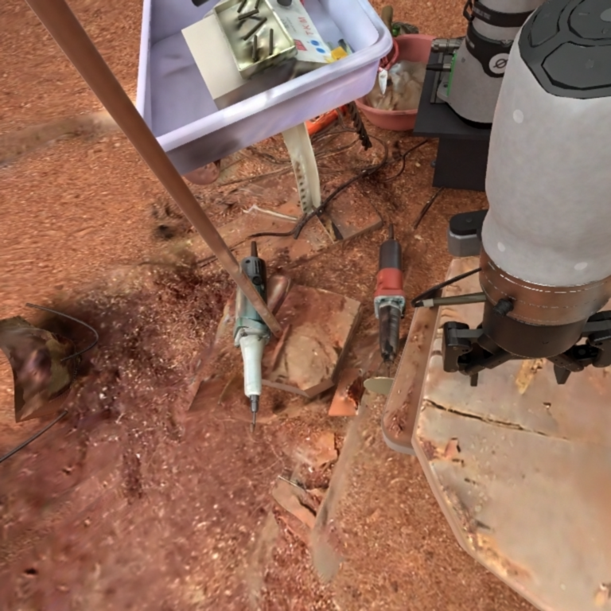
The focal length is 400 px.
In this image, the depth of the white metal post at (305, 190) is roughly 910 mm.
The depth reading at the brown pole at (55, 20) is 235 mm.
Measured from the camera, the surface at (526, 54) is 177 mm away.
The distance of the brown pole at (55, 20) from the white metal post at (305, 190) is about 697 mm.
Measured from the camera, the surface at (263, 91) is 468 mm away.
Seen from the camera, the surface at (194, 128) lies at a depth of 469 mm.
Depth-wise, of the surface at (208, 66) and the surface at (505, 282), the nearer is the surface at (505, 282).
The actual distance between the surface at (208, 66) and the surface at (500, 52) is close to 448 mm.
